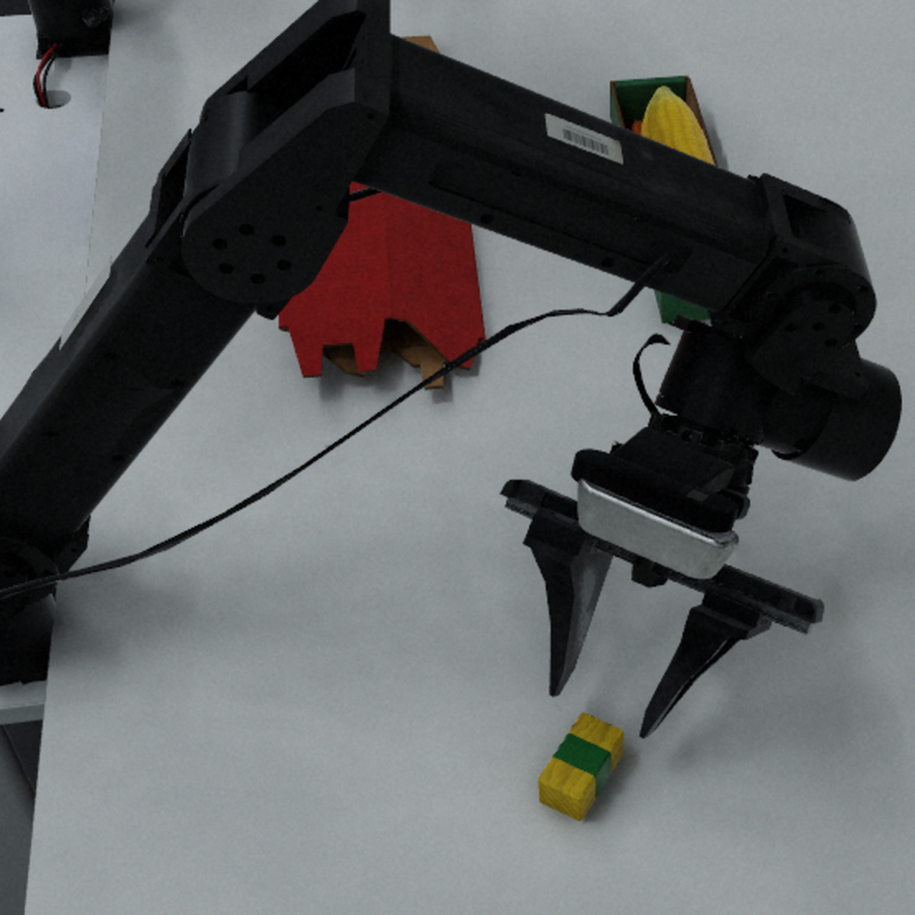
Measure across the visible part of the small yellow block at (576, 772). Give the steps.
Physical span ~ 4.9 cm
Edges: (553, 809), (607, 724)
Span in pixels = sqrt((607 - 553)**2 + (809 - 724)**2) = 101 px
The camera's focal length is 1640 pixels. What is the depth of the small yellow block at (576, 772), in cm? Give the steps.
Depth = focal length * physical span / span in pixels = 1640 * 4.9 / 101 = 79.6 cm
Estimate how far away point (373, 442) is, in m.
0.99
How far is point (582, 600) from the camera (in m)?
0.83
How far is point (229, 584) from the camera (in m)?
0.91
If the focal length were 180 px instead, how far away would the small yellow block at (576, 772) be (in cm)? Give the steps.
Depth = focal length * physical span / span in pixels = 180 * 4.9 / 101 = 8.7 cm
